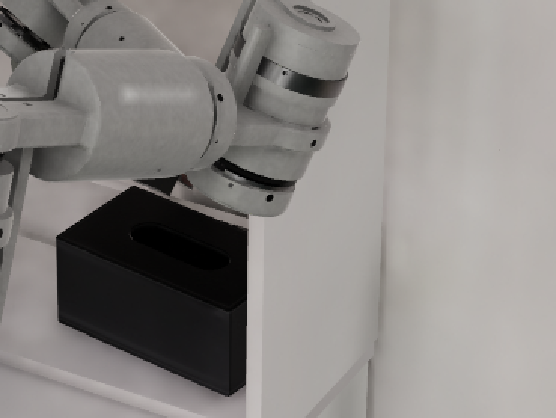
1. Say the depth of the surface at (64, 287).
Depth: 3.23 m.
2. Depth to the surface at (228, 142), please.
2.48 m or so.
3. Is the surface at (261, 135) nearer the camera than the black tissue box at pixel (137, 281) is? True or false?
True
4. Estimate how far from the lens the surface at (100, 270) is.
Estimated at 3.19 m.
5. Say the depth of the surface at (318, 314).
About 3.12 m.
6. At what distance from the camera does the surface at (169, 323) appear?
That's 3.16 m.
